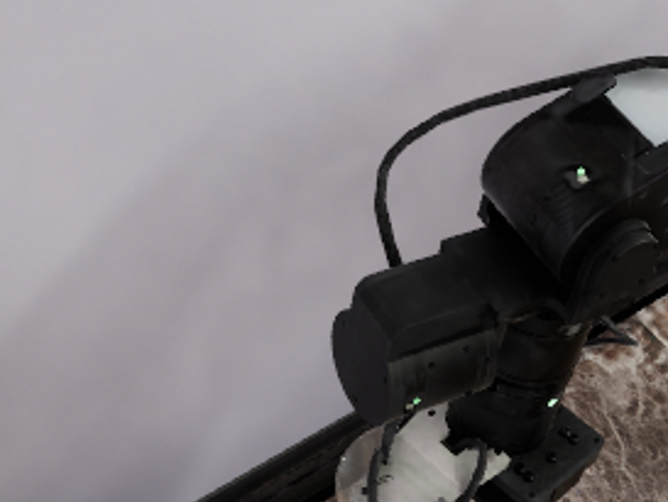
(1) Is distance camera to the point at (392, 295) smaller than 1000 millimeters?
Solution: yep
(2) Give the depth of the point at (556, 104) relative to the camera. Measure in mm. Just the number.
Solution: 665
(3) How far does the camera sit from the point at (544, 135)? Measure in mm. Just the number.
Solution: 657
